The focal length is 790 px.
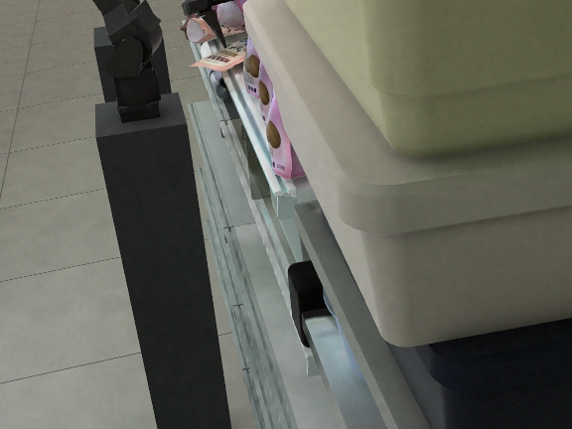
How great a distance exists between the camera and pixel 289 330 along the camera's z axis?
5.491 ft

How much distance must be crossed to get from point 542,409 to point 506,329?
75 mm

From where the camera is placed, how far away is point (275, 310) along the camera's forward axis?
1.737 metres

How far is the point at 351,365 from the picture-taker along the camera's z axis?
36.81 inches

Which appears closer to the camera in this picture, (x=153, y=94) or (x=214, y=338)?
(x=153, y=94)

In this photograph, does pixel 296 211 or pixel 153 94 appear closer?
pixel 296 211

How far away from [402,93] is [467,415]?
0.820 feet

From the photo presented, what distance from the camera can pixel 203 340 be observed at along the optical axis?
143.3 centimetres

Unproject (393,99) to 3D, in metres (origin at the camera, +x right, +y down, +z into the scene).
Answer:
(0.061, -0.065, 0.447)

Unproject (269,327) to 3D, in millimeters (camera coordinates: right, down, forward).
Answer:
(-35, 240, 1687)

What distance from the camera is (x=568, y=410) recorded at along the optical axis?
57.7 centimetres

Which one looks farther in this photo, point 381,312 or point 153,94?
point 153,94

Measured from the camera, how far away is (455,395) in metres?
0.553

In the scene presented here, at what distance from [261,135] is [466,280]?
2.273 feet

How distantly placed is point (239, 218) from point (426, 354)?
5.114ft

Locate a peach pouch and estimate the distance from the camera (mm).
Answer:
(236, 54), 1417 mm

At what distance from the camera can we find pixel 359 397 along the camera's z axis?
0.913 metres

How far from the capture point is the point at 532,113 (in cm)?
46.3
